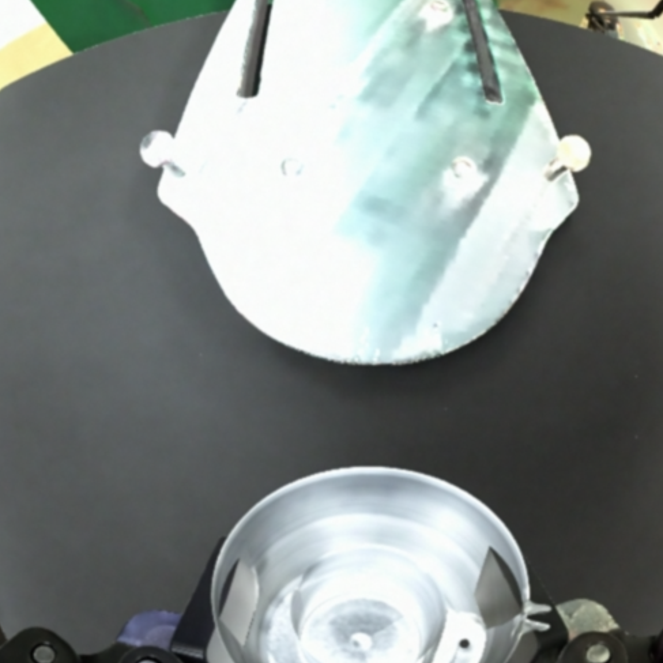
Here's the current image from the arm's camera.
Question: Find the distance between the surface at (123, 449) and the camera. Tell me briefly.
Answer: Depth: 167 mm.

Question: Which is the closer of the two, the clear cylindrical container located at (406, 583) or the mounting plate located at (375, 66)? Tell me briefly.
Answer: The clear cylindrical container, it seems.

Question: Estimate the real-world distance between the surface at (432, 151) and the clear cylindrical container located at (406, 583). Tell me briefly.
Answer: Just about 152 mm.

